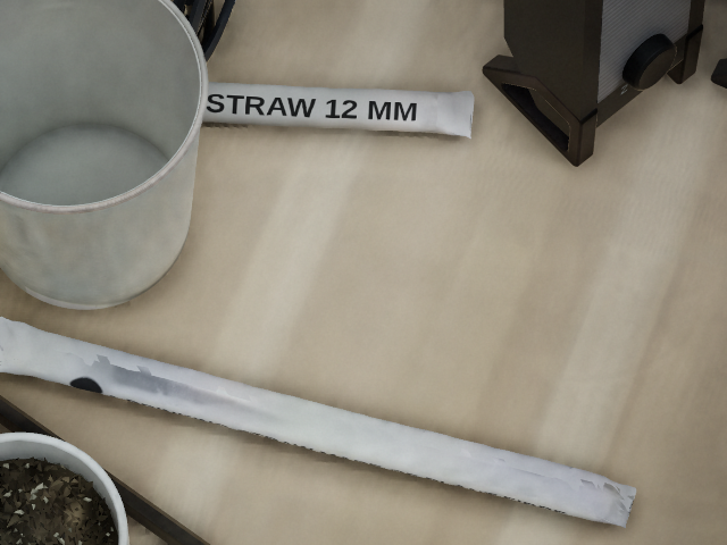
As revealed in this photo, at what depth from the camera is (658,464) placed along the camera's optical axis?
3.341 feet

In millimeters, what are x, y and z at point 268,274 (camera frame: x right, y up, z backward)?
(-38, -1, -1044)

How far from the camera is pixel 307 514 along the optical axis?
3.300 feet

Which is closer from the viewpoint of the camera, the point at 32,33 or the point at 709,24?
the point at 32,33

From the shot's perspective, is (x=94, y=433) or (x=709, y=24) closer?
(x=94, y=433)

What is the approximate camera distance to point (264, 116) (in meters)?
1.059

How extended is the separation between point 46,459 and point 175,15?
16.9 cm

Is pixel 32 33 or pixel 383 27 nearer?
pixel 32 33

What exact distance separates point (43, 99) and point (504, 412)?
21.8 cm

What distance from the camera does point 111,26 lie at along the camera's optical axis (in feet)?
3.256

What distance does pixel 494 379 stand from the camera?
103.0 centimetres

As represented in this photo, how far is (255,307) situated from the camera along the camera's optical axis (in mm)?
1038

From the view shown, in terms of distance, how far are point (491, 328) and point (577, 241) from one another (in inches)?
2.04

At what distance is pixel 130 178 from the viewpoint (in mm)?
1054

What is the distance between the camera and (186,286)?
1041 millimetres

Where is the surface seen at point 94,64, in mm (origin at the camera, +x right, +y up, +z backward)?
(-104, 81, -1019)

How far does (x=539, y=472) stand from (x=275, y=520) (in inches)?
4.01
